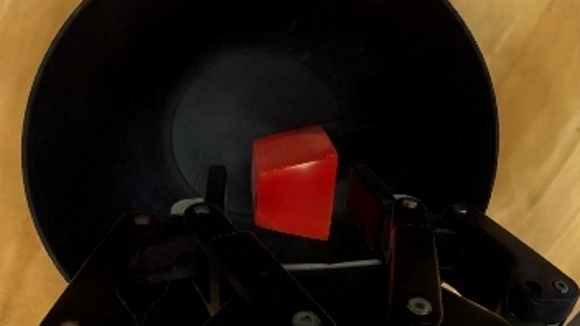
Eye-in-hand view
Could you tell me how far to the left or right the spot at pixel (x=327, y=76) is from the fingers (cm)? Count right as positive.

2.0

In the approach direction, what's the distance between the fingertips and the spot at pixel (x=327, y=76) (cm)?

1.7

